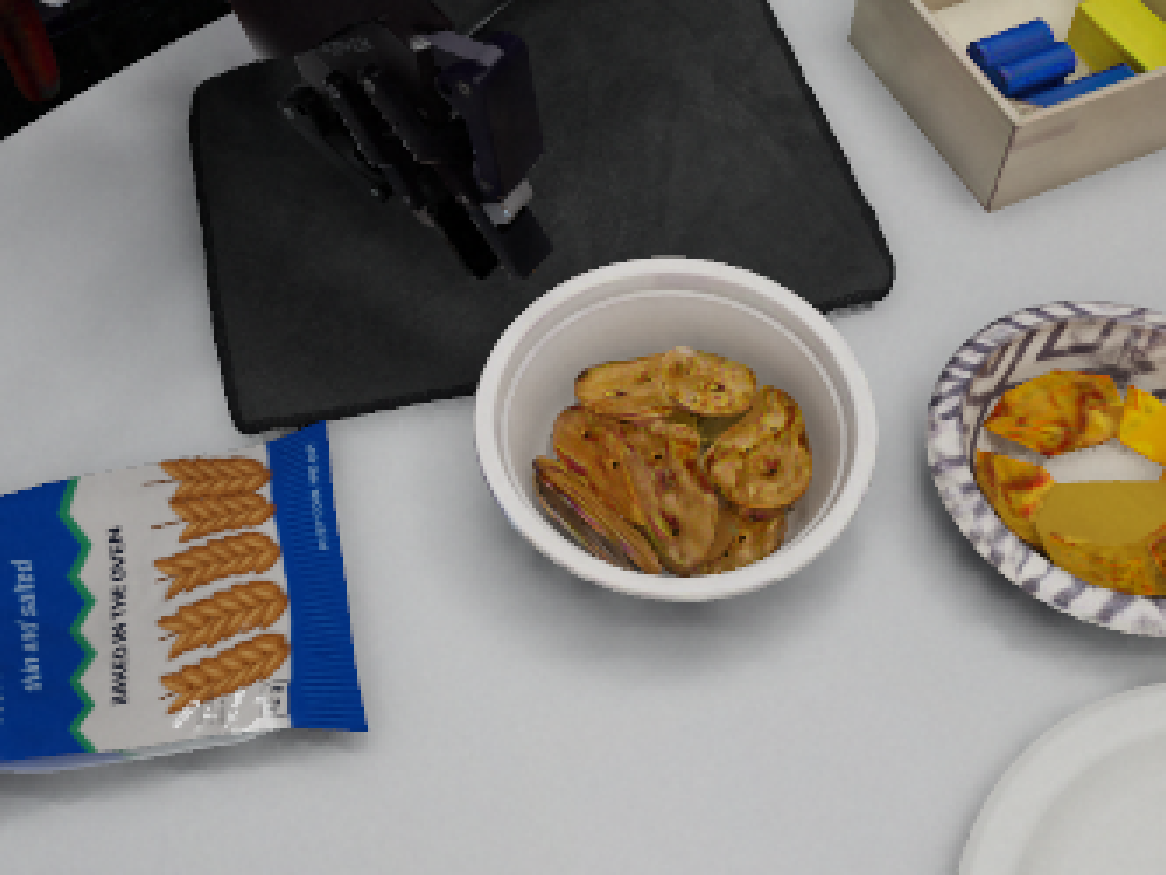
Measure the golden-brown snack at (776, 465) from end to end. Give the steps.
Actual size ~ 4.0 cm
Edges: (734, 427), (805, 492)
Apparent size = sqrt((805 - 734)**2 + (492 - 427)**2) = 96 px
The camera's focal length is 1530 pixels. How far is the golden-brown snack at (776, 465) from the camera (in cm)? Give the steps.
Distance from the camera = focal length * actual size / apparent size = 1530 * 4.0 / 96 = 63.8 cm
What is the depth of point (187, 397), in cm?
68.6
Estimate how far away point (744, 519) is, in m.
0.60
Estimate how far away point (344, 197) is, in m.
0.75
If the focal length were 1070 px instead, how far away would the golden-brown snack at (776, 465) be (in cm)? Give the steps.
Distance from the camera = focal length * actual size / apparent size = 1070 * 4.0 / 96 = 44.6 cm
